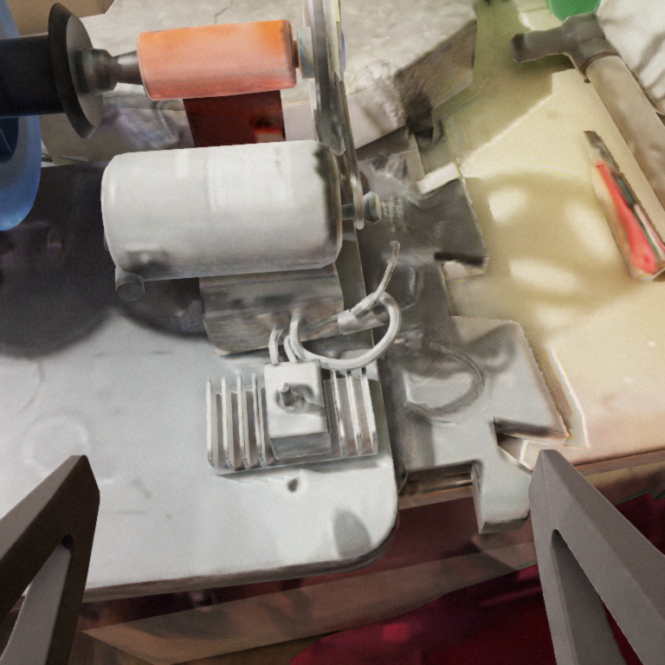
Please report the distance between the lens and the hammer at x=584, y=39. (Unit: inches) Roughly is fine.
About 22 inches.
So which is further, the point at x=325, y=609 or the point at x=644, y=14?
The point at x=325, y=609.
What is the distance between the camera and the point at x=271, y=88 (inches)? Roughly is fine.
About 14 inches.
Less than 8 inches from the camera: is that where the point at x=209, y=151 is?
No.
Camera-to-point at x=315, y=408 range (inches)? Roughly is fine.
About 13 inches.
